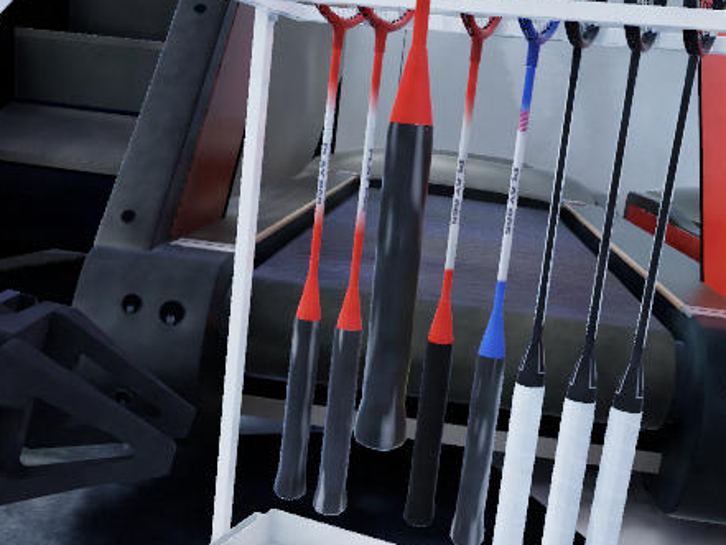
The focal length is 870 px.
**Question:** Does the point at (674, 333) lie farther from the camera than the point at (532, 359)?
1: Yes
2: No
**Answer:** 1: Yes

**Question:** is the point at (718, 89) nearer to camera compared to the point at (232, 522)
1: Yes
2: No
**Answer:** 2: No

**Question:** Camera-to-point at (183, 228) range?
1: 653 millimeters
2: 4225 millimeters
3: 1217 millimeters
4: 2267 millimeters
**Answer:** 3: 1217 millimeters

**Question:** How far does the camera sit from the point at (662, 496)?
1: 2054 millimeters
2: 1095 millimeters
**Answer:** 2: 1095 millimeters

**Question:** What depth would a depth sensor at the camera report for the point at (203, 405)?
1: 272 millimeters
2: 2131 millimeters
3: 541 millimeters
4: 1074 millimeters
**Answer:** 4: 1074 millimeters

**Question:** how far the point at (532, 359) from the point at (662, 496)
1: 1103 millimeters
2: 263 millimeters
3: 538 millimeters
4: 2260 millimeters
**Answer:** 3: 538 millimeters

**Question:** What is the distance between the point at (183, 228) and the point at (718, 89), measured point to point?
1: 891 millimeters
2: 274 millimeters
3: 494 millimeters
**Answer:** 1: 891 millimeters

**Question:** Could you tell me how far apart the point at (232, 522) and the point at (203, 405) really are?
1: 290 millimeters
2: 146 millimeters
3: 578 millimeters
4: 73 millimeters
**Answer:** 2: 146 millimeters

